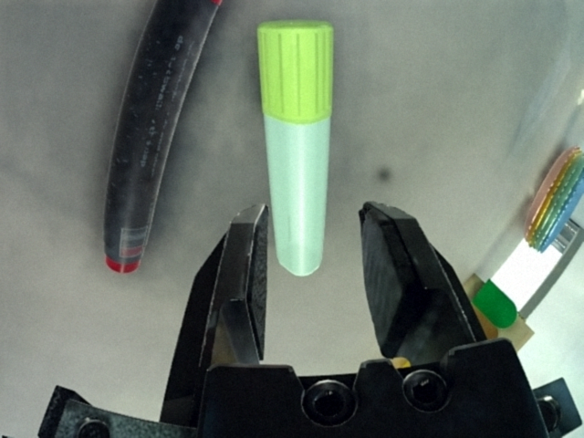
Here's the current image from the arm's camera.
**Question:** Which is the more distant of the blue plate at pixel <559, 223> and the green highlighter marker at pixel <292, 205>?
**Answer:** The blue plate

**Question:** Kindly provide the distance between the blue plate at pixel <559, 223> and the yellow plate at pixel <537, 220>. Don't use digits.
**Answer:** Sixteen centimetres

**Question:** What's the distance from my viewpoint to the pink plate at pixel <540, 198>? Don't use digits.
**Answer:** Thirty-three centimetres

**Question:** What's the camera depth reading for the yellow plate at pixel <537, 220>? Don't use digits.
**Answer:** Thirty-four centimetres

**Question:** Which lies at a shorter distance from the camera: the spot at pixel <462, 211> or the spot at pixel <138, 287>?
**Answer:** The spot at pixel <138, 287>

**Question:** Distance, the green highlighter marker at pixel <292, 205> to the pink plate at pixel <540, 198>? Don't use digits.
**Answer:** Forty-two centimetres

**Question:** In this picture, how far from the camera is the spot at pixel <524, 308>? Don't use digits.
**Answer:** Fifty-five centimetres

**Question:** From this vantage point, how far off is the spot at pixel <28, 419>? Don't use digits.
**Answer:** Fourteen centimetres

